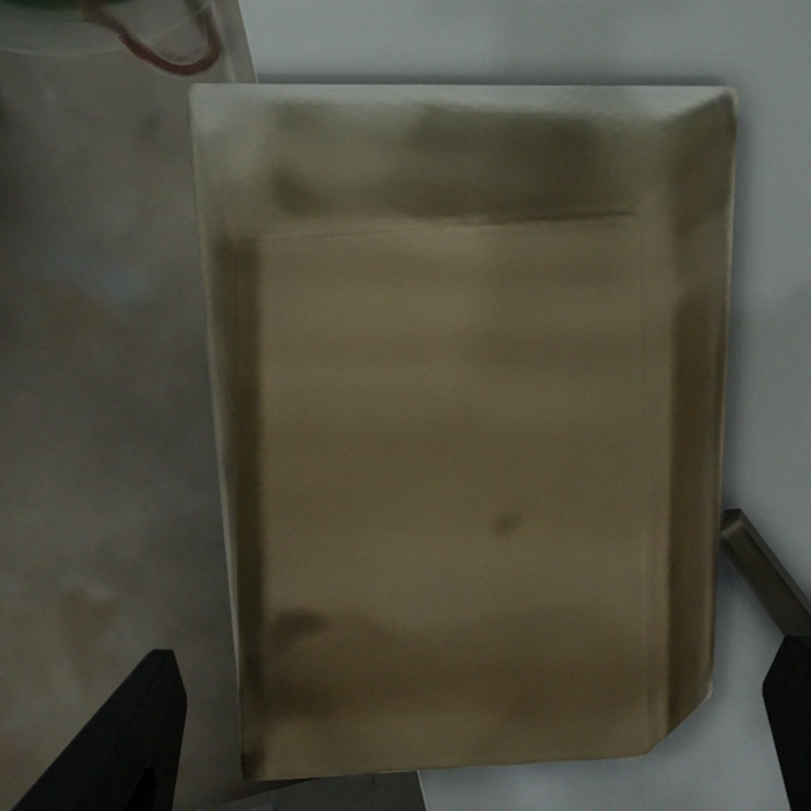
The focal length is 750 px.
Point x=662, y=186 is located 0.082 m from the end effector's fingertips.
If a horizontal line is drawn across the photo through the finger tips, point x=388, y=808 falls below it.
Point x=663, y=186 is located 0.082 m from the end effector's fingertips.
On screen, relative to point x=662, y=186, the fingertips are lower.
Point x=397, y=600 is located 0.016 m from the end effector's fingertips.
